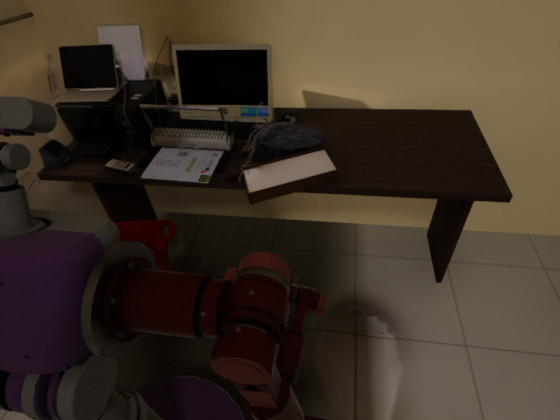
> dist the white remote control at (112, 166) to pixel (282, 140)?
Approximately 2.3 feet
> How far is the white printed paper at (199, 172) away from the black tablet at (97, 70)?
Approximately 2.4 feet
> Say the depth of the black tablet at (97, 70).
Approximately 5.2 feet
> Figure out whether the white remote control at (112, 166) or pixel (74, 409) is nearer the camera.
Pixel (74, 409)
